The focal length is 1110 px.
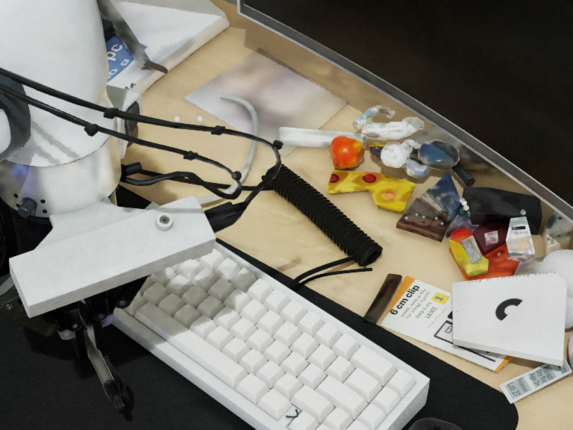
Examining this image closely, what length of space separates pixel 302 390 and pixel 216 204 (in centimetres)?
27.2

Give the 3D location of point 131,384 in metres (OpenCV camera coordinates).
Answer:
(-0.130, 0.143, 0.936)

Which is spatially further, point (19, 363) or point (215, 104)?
point (215, 104)

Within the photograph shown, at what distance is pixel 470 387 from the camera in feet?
3.086

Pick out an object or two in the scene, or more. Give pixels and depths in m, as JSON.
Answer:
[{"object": "black angular block", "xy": [495, 207], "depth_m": 1.072}, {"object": "silvery white angular block", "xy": [519, 240], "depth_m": 1.043}, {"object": "dark blue triangular block", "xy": [449, 192], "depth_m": 1.096}, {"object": "black coiled cable", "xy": [285, 187], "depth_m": 1.098}]

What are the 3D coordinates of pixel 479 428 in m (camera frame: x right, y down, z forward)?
(0.158, 0.174, 0.910)

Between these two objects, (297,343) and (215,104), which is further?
(215,104)

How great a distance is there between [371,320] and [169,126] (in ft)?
1.344

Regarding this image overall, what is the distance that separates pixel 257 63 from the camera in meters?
1.275

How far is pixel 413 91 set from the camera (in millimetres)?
1056

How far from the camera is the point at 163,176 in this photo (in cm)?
80.4

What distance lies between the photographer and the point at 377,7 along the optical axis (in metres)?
1.037

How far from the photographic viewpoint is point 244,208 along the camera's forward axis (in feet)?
2.545

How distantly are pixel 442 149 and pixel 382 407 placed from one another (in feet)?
1.065

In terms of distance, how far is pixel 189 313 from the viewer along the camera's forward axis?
954 millimetres

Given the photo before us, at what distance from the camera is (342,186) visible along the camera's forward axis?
1.117 m

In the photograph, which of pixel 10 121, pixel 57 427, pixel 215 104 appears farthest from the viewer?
pixel 215 104

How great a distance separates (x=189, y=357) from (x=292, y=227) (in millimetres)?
205
